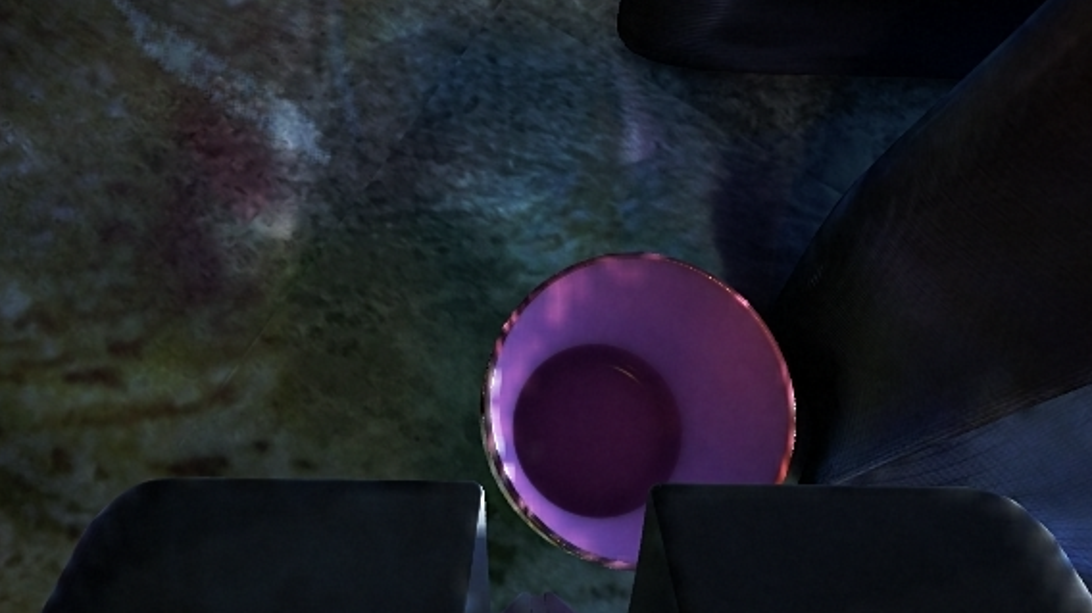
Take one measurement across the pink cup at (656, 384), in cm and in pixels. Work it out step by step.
Actual size ≈ 7.7 cm
Edge pixels: (501, 479), (763, 321)
Size in pixels = sqrt((763 - 501)^2 + (479 - 321)^2) = 306 px
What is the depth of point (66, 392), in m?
0.33
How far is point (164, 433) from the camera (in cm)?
33.0
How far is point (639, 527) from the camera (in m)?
0.28
